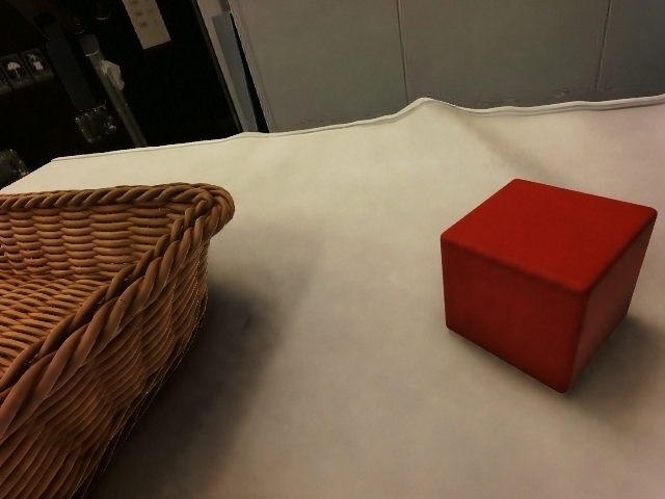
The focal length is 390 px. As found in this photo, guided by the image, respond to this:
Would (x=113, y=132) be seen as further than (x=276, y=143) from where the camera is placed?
Yes

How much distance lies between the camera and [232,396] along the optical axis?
0.162m

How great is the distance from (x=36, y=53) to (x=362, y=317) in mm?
1795

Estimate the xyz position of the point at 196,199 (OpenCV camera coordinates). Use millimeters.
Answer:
(-66, -25, 189)

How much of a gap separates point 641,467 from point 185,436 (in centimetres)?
15.2

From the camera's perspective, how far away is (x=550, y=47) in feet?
2.621

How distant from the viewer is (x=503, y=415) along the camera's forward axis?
0.132m

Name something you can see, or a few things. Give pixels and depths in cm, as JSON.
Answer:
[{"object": "red cube", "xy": [550, 314], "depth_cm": 11.8}]

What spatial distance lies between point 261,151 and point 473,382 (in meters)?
0.331

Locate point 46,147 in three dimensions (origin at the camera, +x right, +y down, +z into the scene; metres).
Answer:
(-1.064, -0.380, 1.438)

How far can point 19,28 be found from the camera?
135.0 centimetres

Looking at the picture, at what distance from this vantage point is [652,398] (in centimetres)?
12.6

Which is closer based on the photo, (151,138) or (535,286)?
(535,286)

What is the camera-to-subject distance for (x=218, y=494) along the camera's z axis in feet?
0.429

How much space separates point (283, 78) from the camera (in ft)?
3.312

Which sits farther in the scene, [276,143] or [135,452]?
[276,143]

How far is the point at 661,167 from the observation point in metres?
0.228

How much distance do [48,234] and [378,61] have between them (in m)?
0.850
